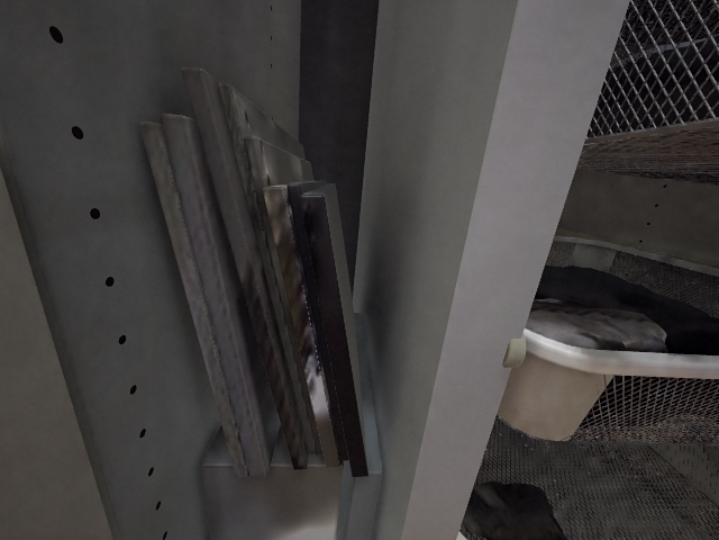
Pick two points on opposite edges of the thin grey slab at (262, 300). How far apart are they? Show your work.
Physical size ≈ 29.0 cm
Edge pixels: (197, 67), (307, 457)
Size in pixels = sqrt((307 - 197)^2 + (457 - 67)^2) = 405 px
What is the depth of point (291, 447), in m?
0.224
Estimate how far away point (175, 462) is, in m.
0.197
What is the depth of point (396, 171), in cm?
27.2
